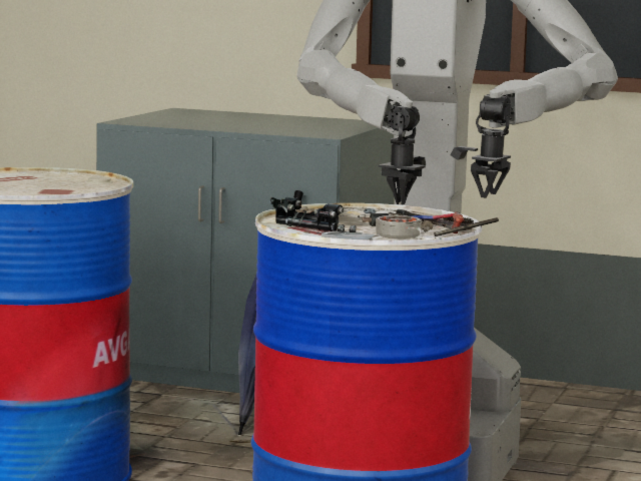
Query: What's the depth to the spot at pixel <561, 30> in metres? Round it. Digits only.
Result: 4.6
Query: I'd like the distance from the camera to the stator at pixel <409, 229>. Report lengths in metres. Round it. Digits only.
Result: 4.3
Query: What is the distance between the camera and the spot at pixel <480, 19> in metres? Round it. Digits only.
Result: 5.0
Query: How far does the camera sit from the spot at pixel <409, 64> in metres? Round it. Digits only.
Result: 4.7
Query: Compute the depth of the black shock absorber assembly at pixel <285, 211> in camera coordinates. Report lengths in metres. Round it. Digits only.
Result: 4.4
